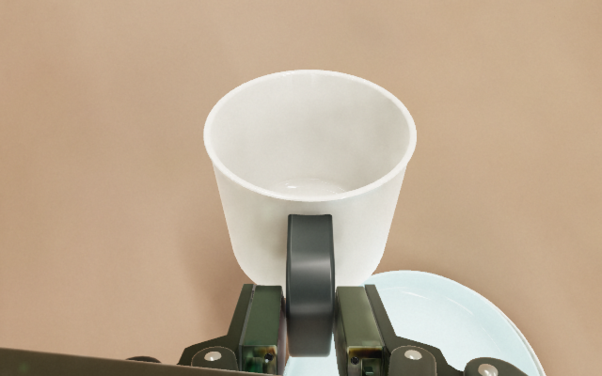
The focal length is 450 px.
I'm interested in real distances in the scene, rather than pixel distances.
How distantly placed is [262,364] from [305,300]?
2.7cm

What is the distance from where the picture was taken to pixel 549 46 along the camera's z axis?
44.2 centimetres

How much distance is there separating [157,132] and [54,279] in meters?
0.136

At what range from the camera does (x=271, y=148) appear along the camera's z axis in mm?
251

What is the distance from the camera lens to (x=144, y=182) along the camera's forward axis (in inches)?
13.94

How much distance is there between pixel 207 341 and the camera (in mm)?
136

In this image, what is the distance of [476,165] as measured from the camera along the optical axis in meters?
0.387

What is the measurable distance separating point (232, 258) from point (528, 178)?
260mm

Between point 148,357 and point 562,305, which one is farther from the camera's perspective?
point 562,305

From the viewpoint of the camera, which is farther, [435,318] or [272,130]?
[435,318]

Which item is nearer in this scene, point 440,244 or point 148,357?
point 148,357

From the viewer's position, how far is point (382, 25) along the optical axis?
0.432 metres

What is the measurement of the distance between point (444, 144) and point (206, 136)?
26.2cm

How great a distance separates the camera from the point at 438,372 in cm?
12.1

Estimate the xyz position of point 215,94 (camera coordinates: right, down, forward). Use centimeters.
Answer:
(-7.4, -8.1, 38.8)

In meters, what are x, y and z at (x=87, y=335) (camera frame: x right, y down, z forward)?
(-0.149, 0.102, 0.311)

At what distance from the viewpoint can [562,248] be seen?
14.47 inches

